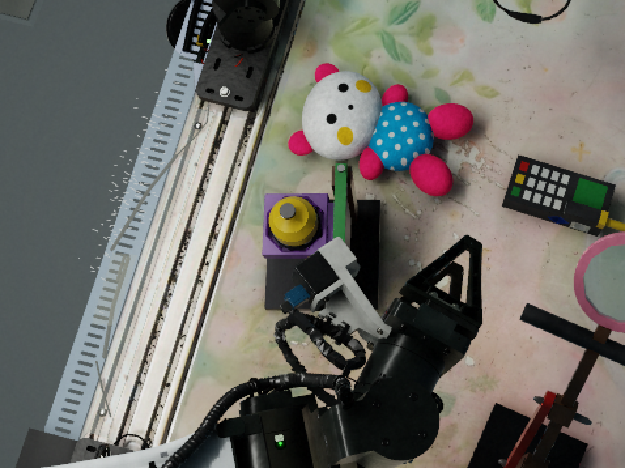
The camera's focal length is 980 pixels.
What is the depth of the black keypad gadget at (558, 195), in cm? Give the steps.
True size ≈ 11.6 cm
Edge pixels: (510, 180), (607, 211)
Size in the image = √((607 - 510)² + (211 - 180)²) = 102 px
Distance from the camera = focal length × true size / size in the image = 980 × 11.6 / 102 = 111.5 cm
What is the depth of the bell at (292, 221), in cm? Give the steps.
True size ≈ 5.6 cm
Edge pixels: (274, 204), (313, 242)
Size in the image = √((313 - 274)² + (242 - 204)²) = 54 px
Distance from the camera = focal length × true size / size in the image = 980 × 5.6 / 54 = 101.6 cm
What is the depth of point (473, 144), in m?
1.161
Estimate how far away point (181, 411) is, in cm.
108.6
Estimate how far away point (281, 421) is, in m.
0.709
